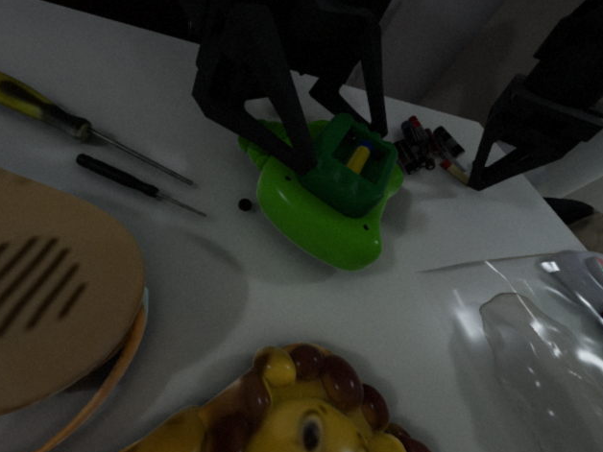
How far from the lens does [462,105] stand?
1.27 m

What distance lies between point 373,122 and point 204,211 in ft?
0.46

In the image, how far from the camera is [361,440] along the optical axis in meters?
0.11

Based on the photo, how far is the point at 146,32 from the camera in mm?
249

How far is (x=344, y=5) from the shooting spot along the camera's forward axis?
7.03 inches

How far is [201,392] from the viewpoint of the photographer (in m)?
0.12

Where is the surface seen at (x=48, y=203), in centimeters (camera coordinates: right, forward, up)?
(-9.7, 9.3, 0.8)

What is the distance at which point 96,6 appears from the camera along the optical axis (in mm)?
907

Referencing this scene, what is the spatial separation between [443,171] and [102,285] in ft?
1.18

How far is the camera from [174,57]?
0.24m

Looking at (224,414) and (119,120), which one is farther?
(119,120)

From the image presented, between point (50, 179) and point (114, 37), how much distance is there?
170mm

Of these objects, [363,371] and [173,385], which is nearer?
[173,385]

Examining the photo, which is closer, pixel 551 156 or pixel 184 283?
pixel 184 283

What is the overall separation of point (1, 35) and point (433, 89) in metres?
1.62

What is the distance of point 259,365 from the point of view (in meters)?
0.12

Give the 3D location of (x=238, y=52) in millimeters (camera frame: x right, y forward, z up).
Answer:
(-30, 122, 83)

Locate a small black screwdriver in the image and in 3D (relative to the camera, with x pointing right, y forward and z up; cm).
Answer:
[114,173], at (-11.2, 14.8, 3.1)
